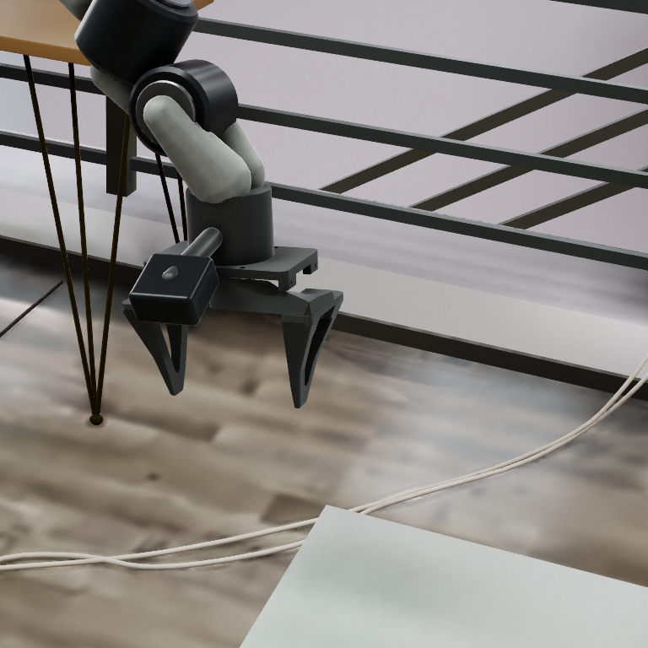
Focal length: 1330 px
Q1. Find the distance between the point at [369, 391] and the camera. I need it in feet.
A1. 9.0

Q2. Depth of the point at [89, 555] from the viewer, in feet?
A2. 7.2

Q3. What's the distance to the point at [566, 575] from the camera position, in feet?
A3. 3.4

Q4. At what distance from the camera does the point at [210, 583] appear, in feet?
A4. 7.1

